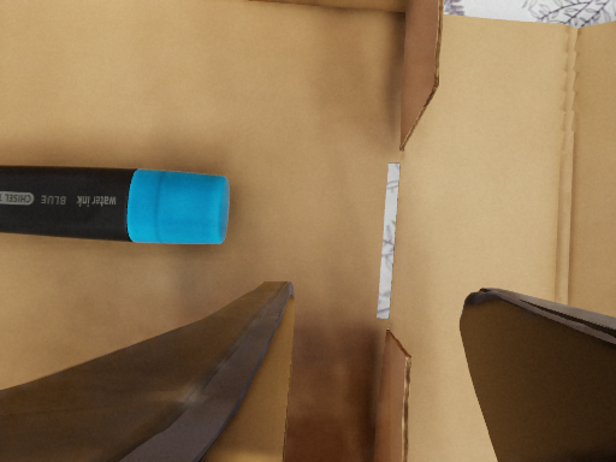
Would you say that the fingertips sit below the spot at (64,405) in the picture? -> no
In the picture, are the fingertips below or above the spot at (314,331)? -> above
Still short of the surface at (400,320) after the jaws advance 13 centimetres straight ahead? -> no
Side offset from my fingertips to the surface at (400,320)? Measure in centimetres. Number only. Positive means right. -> 2.1
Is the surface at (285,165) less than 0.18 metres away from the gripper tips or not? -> yes
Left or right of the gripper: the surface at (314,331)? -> left
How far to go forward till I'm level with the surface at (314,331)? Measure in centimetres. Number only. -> 5.2
